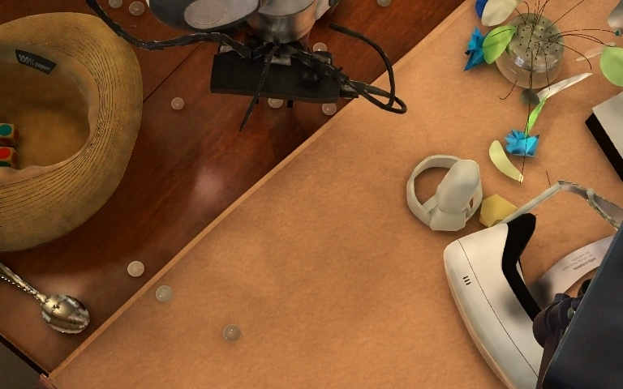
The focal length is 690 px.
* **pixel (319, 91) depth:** 27.8 in
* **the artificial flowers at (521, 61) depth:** 35.6 in
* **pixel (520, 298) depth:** 28.7 in
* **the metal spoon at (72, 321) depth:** 30.7 in
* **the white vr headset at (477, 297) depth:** 28.8 in
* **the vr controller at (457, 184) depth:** 29.5 in
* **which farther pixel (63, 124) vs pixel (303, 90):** pixel (63, 124)
